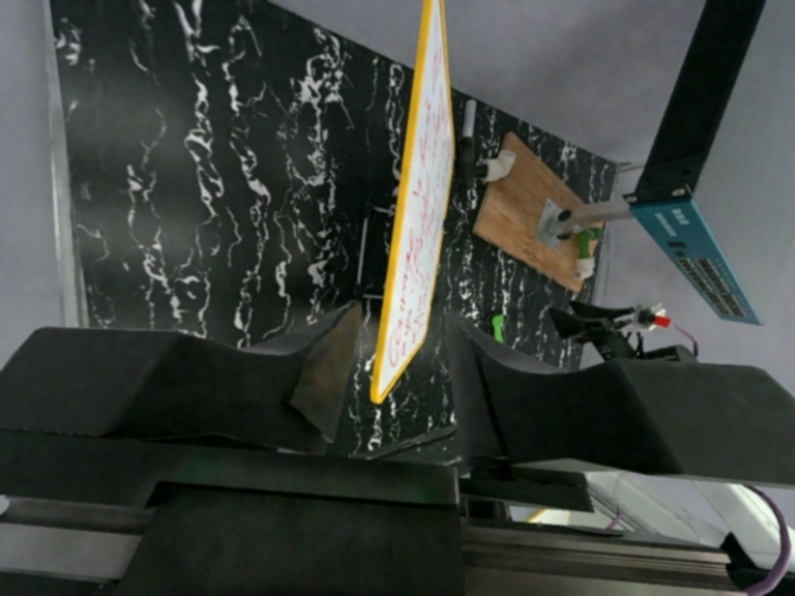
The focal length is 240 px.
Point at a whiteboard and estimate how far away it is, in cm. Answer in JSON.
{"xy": [403, 295], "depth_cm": 23.8}
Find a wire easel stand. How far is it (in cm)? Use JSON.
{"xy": [370, 206], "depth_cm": 38.9}
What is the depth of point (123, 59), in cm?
25.7
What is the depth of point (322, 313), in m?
0.393
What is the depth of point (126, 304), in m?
0.288
